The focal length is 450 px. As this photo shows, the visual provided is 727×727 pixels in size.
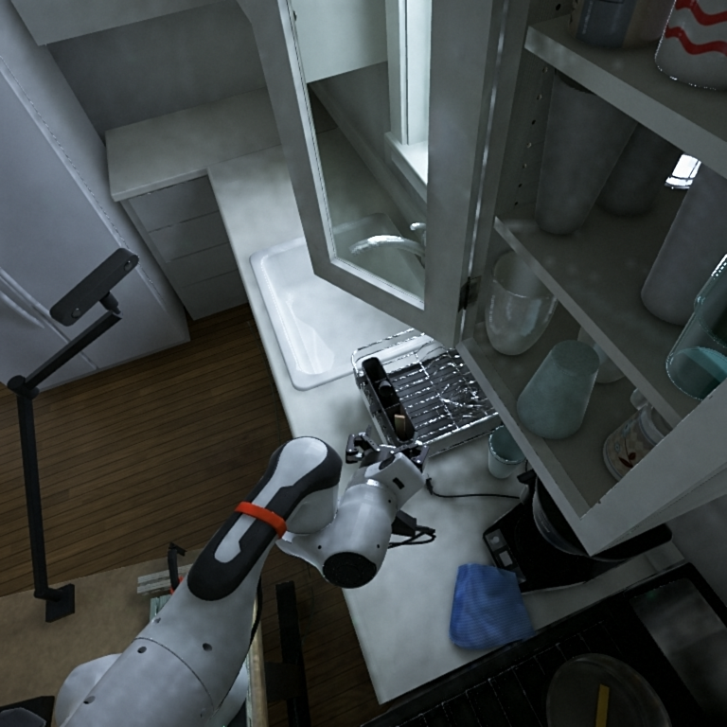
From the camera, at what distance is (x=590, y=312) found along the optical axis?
471 millimetres

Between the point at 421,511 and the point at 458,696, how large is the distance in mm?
357

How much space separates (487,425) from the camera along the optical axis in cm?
110.0

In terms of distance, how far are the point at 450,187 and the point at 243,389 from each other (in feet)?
6.830

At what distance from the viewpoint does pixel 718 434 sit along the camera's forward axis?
12.54 inches

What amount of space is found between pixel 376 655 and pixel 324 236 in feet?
2.721

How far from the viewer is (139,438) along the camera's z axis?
230.8 centimetres

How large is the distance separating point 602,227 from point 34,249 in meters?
2.114

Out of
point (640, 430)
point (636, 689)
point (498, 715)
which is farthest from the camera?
point (498, 715)

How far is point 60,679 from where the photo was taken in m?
1.060

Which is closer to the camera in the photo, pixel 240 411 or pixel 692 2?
pixel 692 2

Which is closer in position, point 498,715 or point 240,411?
point 498,715

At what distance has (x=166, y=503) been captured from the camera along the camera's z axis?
210.2 centimetres

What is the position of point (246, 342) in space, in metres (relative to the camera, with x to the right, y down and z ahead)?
(-0.670, -0.122, 2.603)

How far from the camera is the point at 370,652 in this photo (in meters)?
0.931

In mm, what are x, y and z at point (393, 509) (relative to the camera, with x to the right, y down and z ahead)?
(45, 222, 690)

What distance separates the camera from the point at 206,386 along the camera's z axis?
96.56 inches
